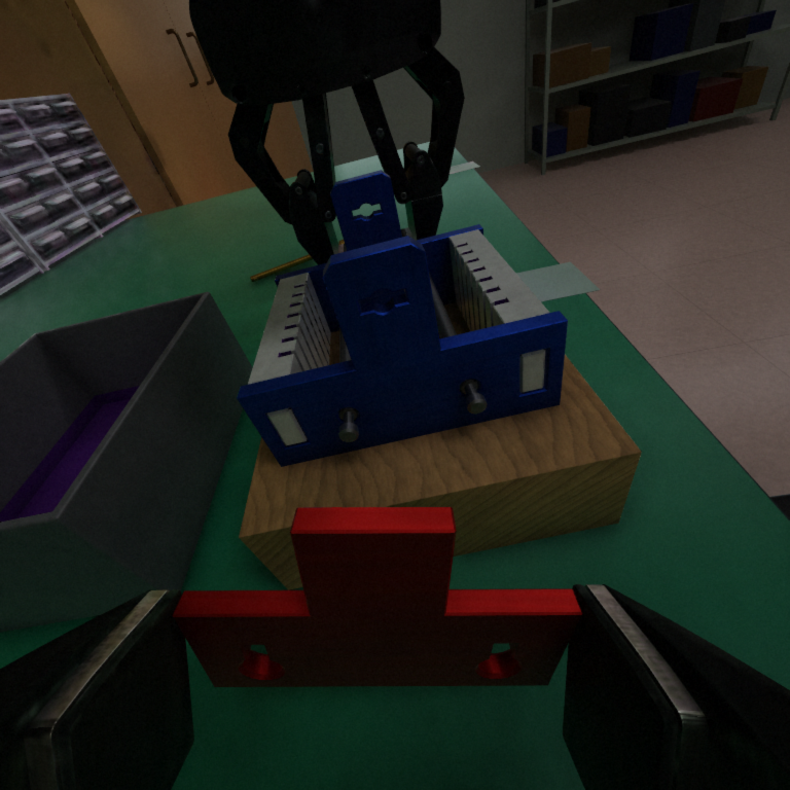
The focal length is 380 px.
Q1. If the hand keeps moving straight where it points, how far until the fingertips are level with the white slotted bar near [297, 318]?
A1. Approx. 8.9 cm

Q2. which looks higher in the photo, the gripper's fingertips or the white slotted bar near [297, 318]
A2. The white slotted bar near [297, 318]

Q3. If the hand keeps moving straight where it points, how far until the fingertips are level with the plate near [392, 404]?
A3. Approx. 6.2 cm

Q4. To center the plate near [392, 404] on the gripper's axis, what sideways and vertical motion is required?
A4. 0.2 cm to the right, 3.2 cm up

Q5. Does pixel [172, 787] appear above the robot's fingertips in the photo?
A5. No

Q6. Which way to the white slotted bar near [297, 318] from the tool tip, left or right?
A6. Left

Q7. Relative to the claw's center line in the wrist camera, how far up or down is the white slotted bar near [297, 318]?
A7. 6.1 cm up

